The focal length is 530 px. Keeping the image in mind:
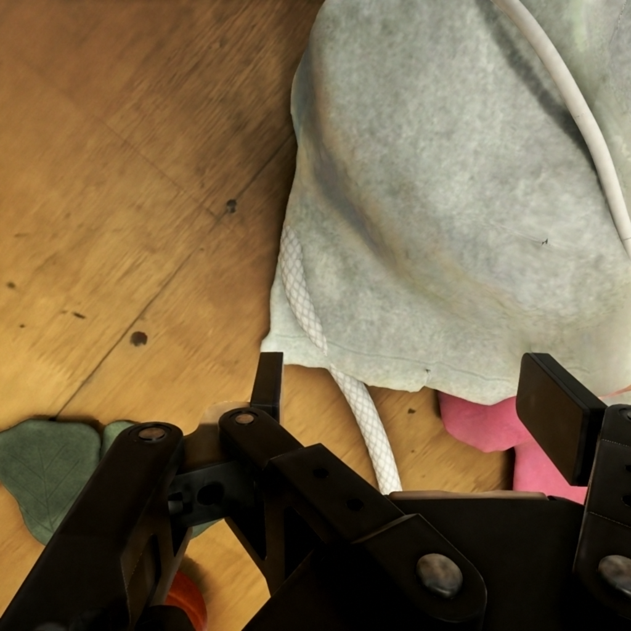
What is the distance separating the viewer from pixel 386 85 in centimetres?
21.1

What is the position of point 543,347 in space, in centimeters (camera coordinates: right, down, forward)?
(10.4, 1.4, 24.2)

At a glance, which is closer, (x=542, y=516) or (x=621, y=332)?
(x=542, y=516)

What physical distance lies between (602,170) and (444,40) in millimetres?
77

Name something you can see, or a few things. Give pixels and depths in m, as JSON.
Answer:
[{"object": "white cord", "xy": [598, 147], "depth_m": 0.193}, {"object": "thick white rope", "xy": [382, 461], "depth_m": 0.317}]

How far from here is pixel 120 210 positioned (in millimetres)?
277

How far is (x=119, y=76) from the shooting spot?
25.9cm

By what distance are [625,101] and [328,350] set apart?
0.578 ft

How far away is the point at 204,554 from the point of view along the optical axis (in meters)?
0.34

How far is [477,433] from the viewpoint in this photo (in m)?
0.30

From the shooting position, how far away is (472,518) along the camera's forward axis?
9.1cm

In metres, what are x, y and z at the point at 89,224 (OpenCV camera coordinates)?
(-0.118, -0.047, 0.277)

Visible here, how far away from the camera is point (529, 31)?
0.586ft

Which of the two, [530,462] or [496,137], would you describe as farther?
[530,462]

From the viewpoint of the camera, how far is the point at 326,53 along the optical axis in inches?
8.36

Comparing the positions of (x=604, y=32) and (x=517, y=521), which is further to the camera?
(x=604, y=32)

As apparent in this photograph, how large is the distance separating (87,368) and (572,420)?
254mm

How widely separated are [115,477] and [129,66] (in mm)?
227
